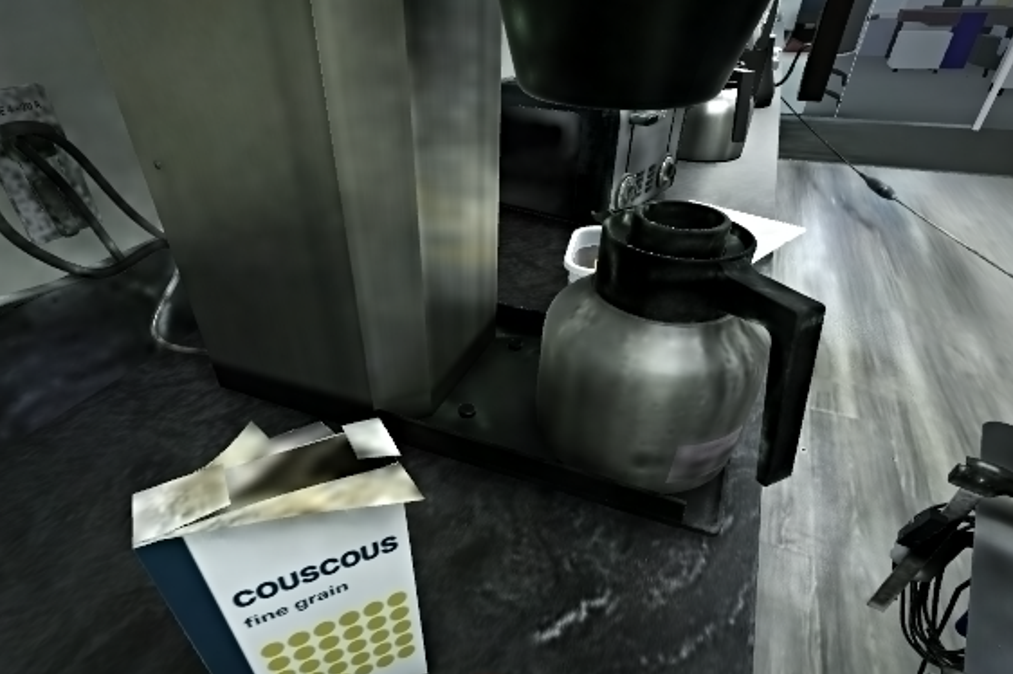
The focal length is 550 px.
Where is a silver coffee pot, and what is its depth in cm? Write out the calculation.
Pixel: (676, 391)
Edge pixels: (544, 325), (810, 380)
Span in the image = √((810 − 544)² + (380 − 325)²) = 272 px
Actual span ≈ 16.9 cm
Depth = focal length × actual span ÷ span in the image = 550 × 16.9 ÷ 272 = 34.2 cm
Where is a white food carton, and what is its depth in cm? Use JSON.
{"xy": [301, 530], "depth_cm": 21.2}
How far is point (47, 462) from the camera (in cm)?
46.3
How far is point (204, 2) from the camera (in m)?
0.309
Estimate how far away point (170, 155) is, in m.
0.384
